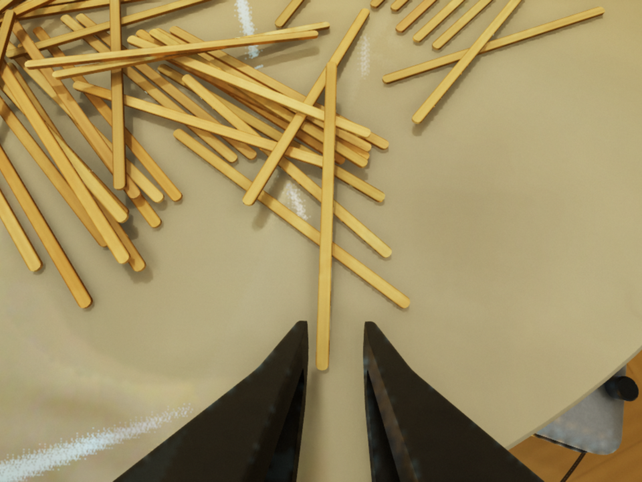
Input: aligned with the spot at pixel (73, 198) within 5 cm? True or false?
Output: false
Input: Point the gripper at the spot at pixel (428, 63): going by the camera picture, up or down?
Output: up
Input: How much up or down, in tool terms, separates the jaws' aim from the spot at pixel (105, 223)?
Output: up 2.2 cm
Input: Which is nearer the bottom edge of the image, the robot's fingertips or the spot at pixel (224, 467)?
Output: the spot at pixel (224, 467)
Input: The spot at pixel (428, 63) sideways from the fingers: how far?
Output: right 4.6 cm
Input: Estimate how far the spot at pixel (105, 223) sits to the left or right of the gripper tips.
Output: left 9.2 cm
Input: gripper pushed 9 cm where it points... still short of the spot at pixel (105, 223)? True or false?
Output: false
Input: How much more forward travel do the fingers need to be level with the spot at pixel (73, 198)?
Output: 5.7 cm
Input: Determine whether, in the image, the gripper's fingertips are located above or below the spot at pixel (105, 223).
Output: below
